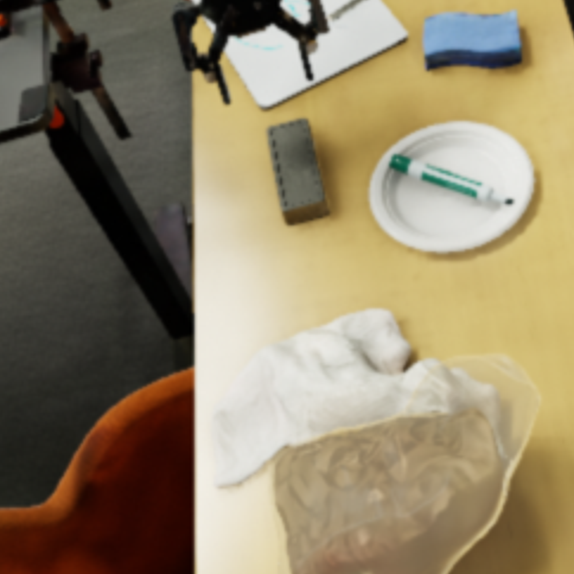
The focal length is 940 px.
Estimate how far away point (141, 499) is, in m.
1.10
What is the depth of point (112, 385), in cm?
189.1
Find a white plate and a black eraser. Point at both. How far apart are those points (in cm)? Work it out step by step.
White plate: pixel (485, 148), depth: about 102.0 cm
Black eraser: pixel (304, 181), depth: about 102.7 cm
Offset across the image: about 19.9 cm
Depth offset = 102.7 - 102.0 = 0.7 cm
Total distance = sqrt(offset across the image^2 + depth offset^2) = sqrt(19.9^2 + 0.7^2) = 19.9 cm
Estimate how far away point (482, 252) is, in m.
0.96
